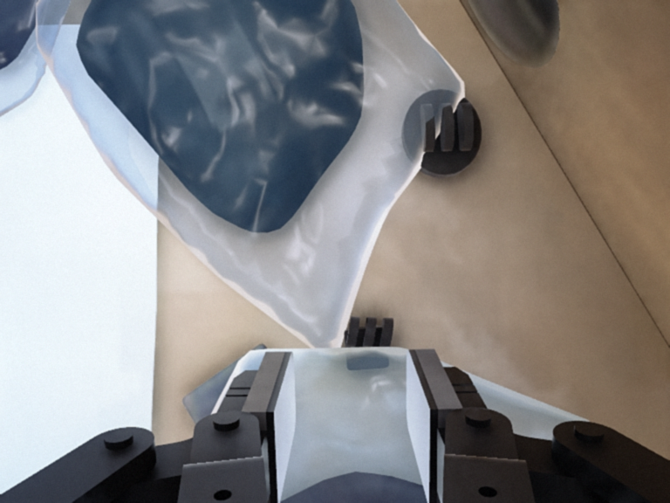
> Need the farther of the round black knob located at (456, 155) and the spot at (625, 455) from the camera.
The round black knob located at (456, 155).
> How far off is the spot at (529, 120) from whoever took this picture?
~20.4 cm.
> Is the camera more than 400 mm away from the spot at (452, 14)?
No.
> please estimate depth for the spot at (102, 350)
~20.1 cm.
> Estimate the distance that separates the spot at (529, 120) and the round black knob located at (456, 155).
~3.3 cm.
